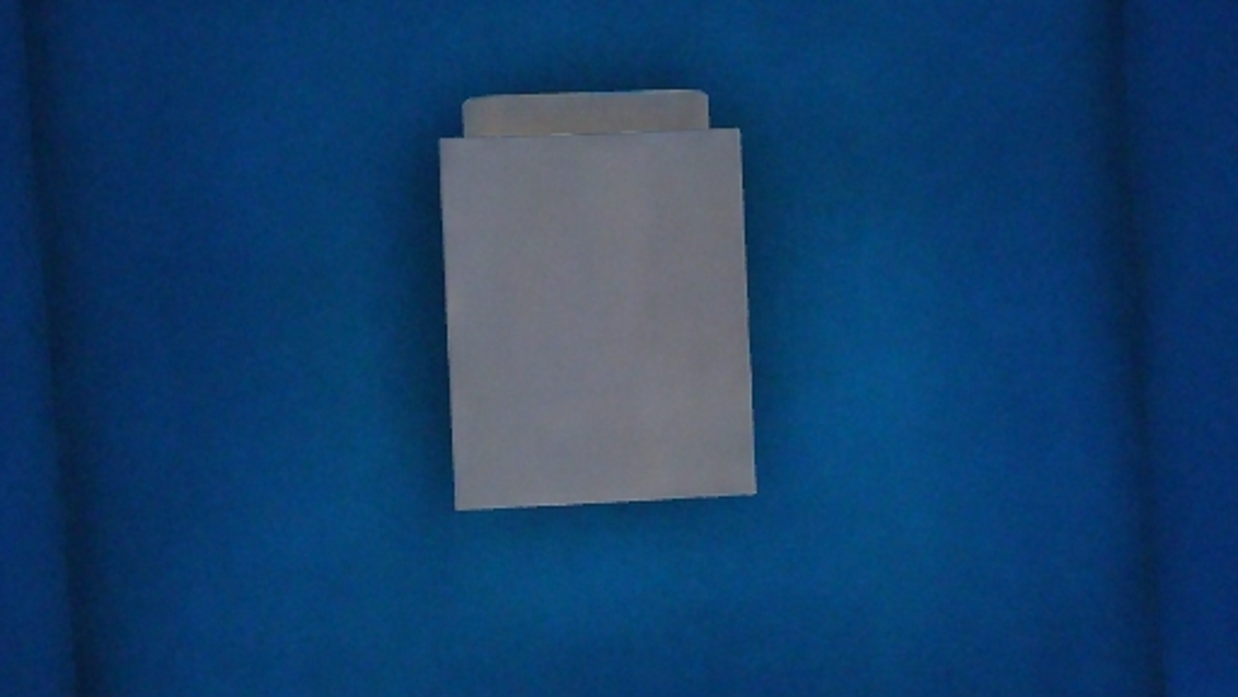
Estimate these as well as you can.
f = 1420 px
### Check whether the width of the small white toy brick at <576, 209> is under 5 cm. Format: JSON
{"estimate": true}

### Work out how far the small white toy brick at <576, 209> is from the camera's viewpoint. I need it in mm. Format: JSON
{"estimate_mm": 148}

